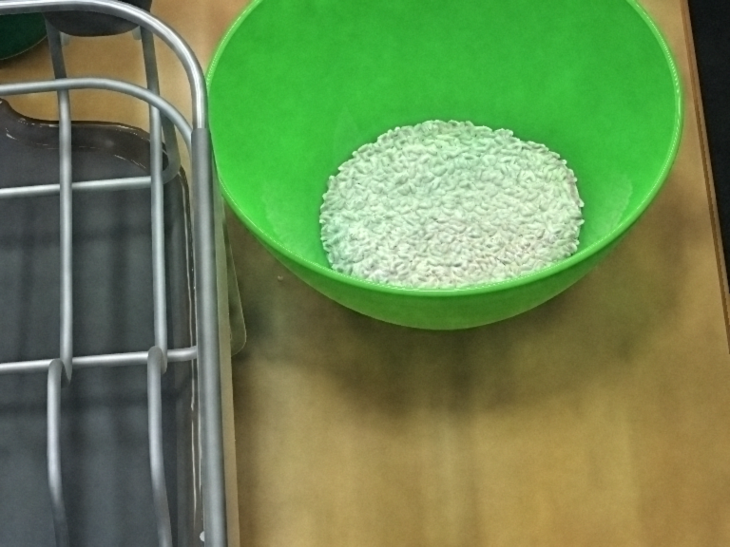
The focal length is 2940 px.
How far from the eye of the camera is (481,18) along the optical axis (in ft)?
3.373

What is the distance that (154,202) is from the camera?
96.5cm

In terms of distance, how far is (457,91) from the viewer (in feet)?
3.409

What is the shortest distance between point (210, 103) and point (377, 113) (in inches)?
3.34

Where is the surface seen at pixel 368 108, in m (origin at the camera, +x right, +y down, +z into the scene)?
(0.001, -0.058, 1.036)

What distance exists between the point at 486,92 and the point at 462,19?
0.028 metres

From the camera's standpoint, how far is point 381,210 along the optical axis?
3.334 ft

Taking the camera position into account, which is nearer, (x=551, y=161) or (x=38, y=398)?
(x=38, y=398)

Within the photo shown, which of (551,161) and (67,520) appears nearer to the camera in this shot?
(67,520)

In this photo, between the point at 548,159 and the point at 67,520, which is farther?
the point at 548,159

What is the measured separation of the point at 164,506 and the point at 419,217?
183 millimetres

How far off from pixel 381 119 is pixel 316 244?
5.7 cm

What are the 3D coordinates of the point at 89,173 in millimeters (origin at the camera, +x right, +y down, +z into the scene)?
(-95, -35, 1014)

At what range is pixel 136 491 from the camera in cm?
92.4

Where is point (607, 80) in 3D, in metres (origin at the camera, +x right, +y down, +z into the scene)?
(0.083, -0.066, 1.007)

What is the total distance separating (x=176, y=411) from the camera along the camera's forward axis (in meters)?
0.943

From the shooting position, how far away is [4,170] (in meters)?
1.017

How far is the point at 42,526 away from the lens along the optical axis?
91.7cm

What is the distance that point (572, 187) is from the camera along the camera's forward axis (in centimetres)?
101.4

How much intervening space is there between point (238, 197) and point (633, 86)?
14.1 cm

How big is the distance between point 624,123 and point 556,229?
43 millimetres
